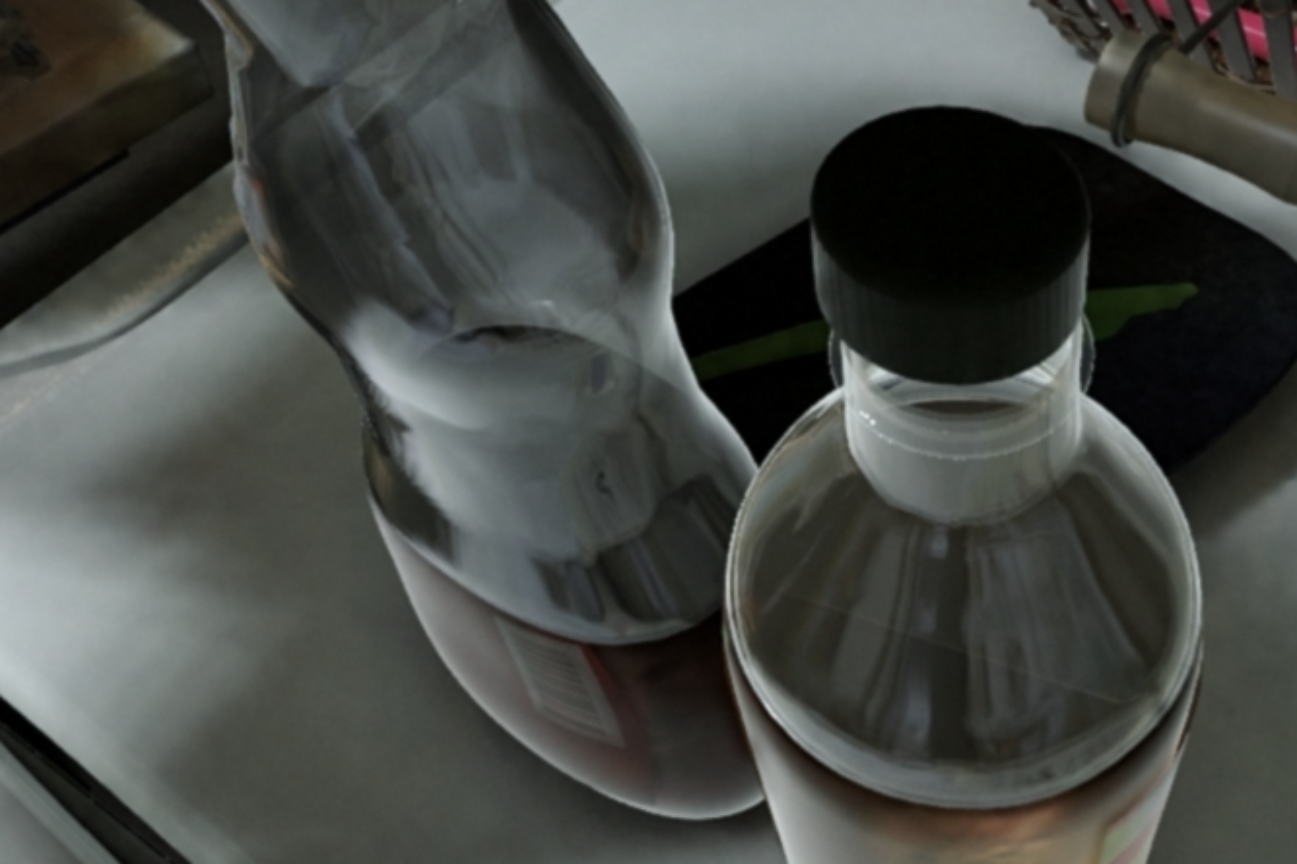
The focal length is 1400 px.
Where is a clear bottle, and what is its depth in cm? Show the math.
Location: (965, 793)
Endpoints: (732, 696), (1203, 663)
Apparent size = √((1203 − 732)² + (696 − 663)²) = 472 px
Physical size ≈ 6.4 cm
Depth = focal length × physical size ÷ apparent size = 1400 × 6.4 ÷ 472 = 19.0 cm
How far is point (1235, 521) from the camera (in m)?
0.339
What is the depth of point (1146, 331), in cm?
35.0
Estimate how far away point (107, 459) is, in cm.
37.0
